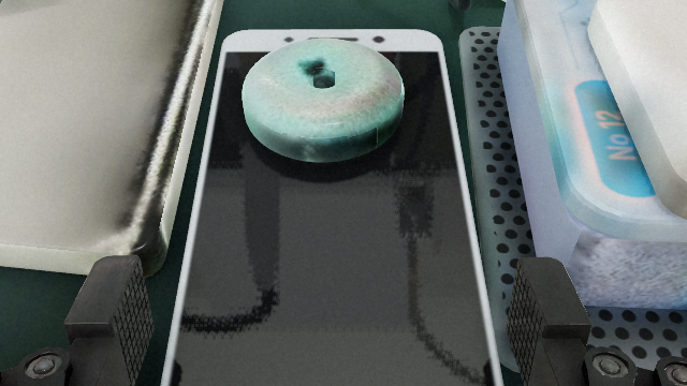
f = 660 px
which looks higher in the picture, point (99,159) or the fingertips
Point (99,159).

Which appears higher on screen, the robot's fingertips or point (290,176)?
Point (290,176).

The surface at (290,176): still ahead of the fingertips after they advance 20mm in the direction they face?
Yes.

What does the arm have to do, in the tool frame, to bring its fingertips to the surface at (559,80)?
Right by 52mm / up by 25mm / forward by 45mm.

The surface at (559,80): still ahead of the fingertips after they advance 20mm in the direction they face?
Yes.

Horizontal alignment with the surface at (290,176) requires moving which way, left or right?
Left.

